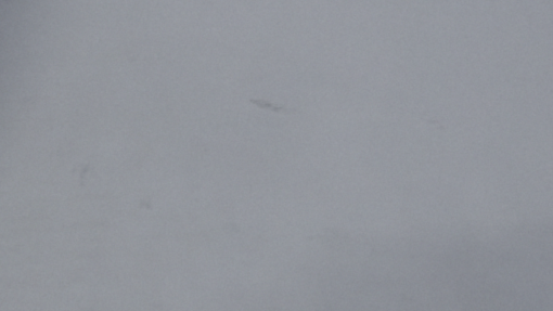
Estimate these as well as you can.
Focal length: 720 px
(1) Is it more than 2.9 inches from the camera to point (429, 238)?
Solution: yep
(2) Where along the depth axis is point (511, 288), counting from the camera (inches)?
Solution: about 6.4 inches
(3) What depth does the camera see point (397, 35) at (inches)?
Solution: about 9.1 inches
(4) I want to know how far point (17, 94) is from the camera. (Unit: inches)
Solution: about 7.9 inches
(5) Please determine whether point (131, 74) is closer to the camera than point (68, 215).
Solution: nope
(6) Calculate the distance from point (68, 215) to point (131, 74). (Unit: inches)
Solution: about 2.2 inches
